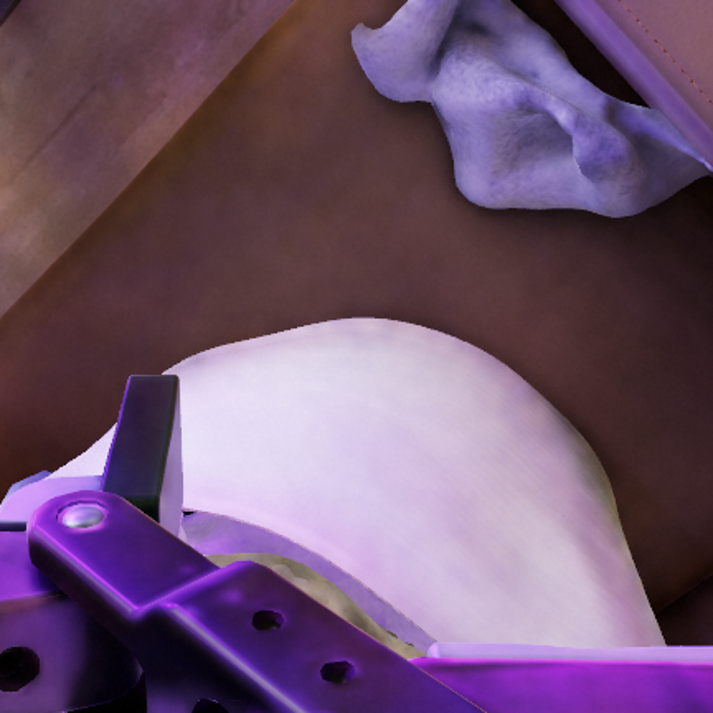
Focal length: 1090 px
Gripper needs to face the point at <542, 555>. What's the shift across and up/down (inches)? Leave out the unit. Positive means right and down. +4.4, +9.3
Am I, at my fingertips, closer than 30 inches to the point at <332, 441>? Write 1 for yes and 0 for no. 1
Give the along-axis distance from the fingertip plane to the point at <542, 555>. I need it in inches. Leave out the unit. 12.1
